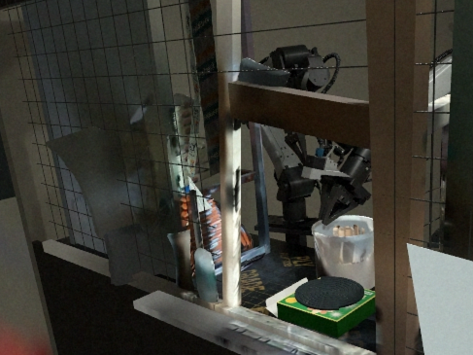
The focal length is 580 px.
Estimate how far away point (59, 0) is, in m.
1.28
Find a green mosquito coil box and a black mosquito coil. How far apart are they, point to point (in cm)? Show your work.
Green mosquito coil box: at (283, 308), depth ≈ 106.4 cm
Black mosquito coil: at (334, 299), depth ≈ 104.9 cm
Gap in the image plane ≈ 9.3 cm
Depth gap = 106.4 − 104.9 = 1.5 cm
Distance = √(gap in the image plane² + depth gap²) = √(9.3² + 1.5²) = 9.4 cm
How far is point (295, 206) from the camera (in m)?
1.51
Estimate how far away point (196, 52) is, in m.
1.03
